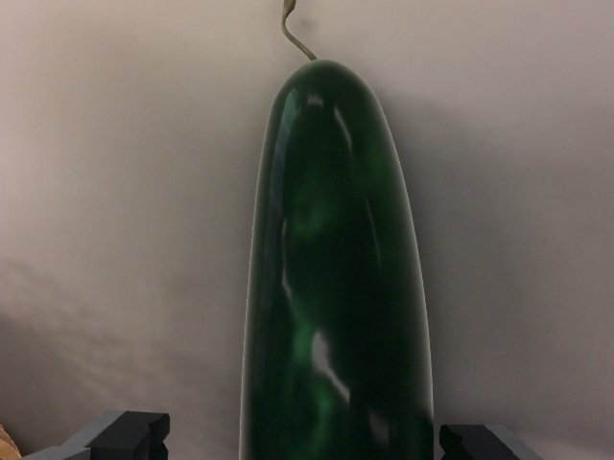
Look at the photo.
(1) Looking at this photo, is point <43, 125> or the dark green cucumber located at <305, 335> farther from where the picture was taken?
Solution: Probably point <43, 125>.
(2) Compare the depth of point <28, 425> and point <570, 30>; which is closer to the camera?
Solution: That's point <570, 30>.
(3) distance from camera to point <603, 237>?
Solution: The camera is 0.084 meters from point <603, 237>.
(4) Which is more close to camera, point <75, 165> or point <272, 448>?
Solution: Going with point <272, 448>.
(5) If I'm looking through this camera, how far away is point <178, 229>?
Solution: 0.115 meters, roughly.
